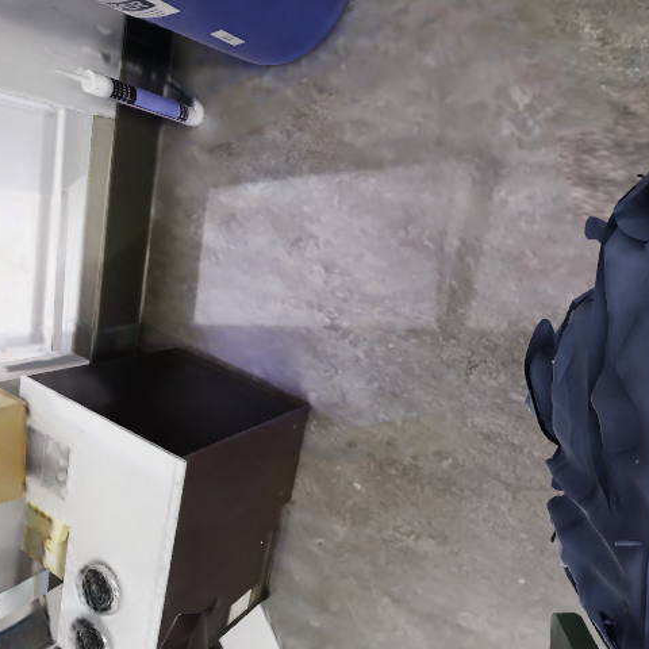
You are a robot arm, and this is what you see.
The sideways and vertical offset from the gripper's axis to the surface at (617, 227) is 4.2in right and 4.3in up.
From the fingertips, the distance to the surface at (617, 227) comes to 7.5in.
